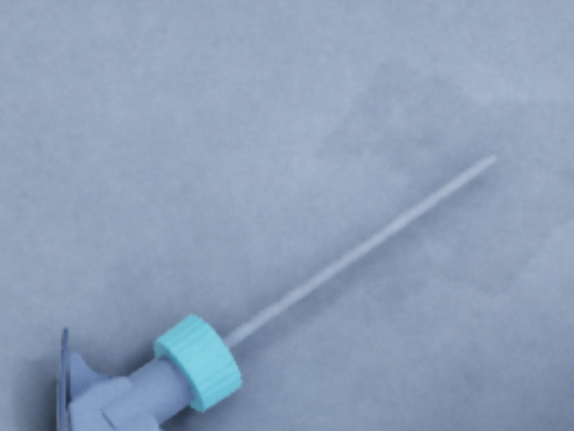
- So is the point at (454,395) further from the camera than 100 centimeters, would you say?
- No.
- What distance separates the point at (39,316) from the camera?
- 59.8 centimeters.
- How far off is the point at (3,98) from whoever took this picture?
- 63.3 centimeters.
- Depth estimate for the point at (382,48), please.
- 65.6 centimeters.
